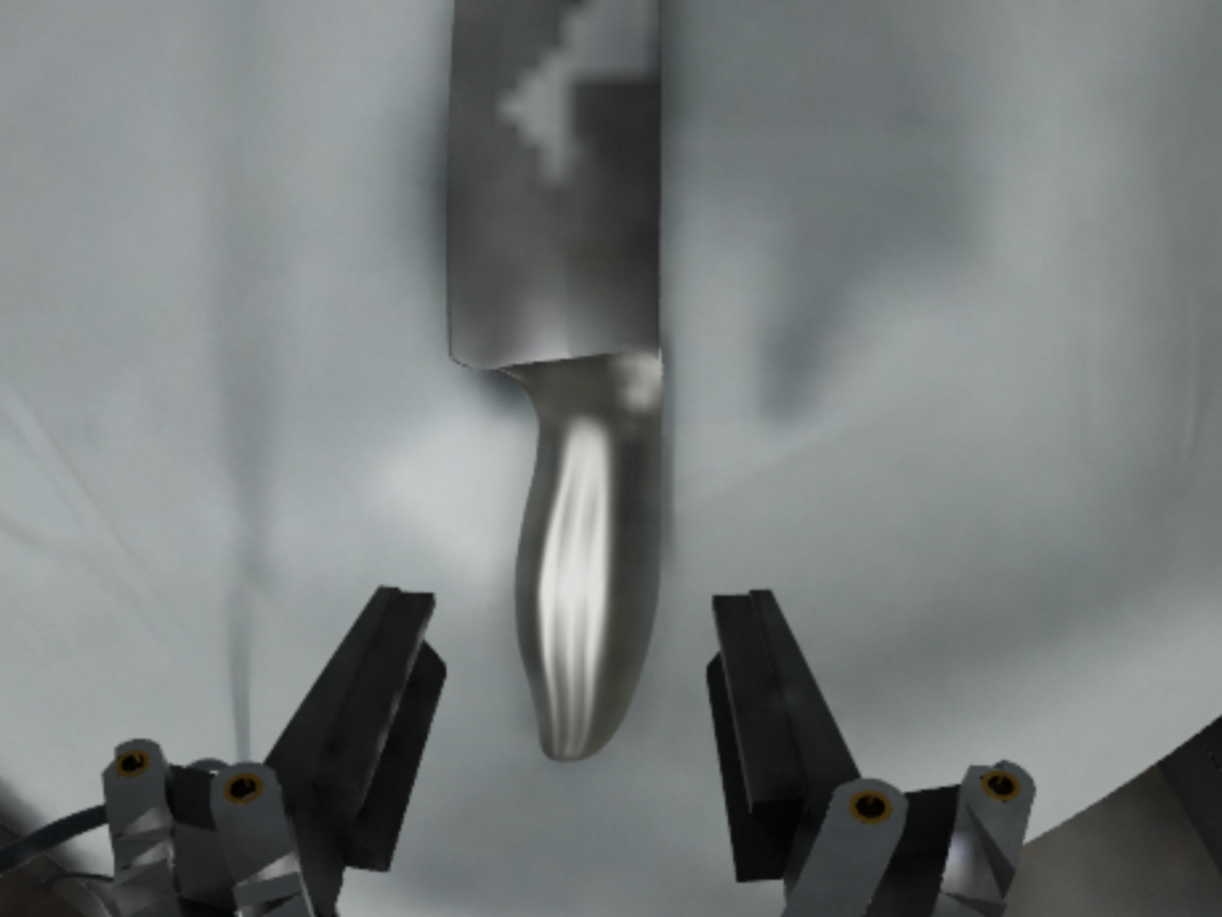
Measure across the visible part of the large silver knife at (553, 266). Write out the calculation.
Real size ~ 4.9 cm
Endpoints: (446, 267), (661, 266)
Size in the image = sqrt((661 - 446)**2 + (267 - 266)**2) = 215 px
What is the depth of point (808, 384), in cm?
18.0
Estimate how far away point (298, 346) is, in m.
0.175
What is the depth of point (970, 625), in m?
0.216
